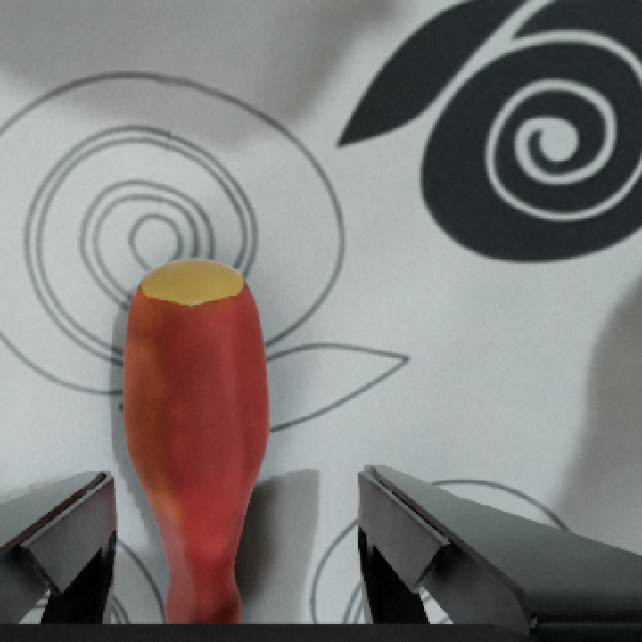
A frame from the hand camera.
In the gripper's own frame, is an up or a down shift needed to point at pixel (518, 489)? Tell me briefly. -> Shift down.
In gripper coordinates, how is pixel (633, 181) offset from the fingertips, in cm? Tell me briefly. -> Approximately 7.2 cm right, 5.1 cm up and 3.0 cm forward.
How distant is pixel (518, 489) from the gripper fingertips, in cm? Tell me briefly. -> It measures 6.5 cm.
